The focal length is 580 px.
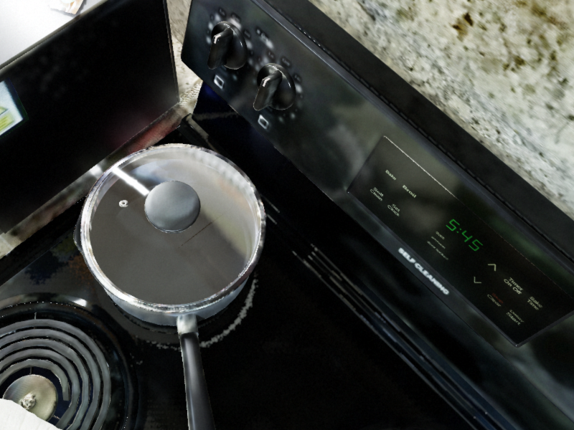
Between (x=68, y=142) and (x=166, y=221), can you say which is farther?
(x=68, y=142)

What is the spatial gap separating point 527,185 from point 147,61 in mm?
480

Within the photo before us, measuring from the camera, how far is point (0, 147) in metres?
0.636

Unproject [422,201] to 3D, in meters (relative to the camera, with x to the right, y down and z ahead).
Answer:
(0.128, -0.012, 0.550)

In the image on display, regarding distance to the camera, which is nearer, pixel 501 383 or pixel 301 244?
pixel 501 383

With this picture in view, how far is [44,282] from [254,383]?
0.289m

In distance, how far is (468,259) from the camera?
0.549 meters

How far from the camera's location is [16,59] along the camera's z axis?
1.854 ft

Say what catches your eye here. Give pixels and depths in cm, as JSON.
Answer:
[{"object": "stove knob", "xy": [276, 97], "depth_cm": 59.4}, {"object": "glass pot lid", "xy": [166, 240], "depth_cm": 63.1}]

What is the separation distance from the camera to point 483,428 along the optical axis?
0.696 metres

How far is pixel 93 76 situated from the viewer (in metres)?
0.674

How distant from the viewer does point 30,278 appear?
71.4 centimetres

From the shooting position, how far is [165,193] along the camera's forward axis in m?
0.612

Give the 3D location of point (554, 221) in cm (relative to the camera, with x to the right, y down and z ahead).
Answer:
(22.8, 0.5, 50.1)

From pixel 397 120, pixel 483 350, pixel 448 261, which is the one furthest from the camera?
pixel 483 350

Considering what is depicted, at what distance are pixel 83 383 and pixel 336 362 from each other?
300mm

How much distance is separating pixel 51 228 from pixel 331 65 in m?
0.423

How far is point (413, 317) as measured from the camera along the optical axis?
70.9cm
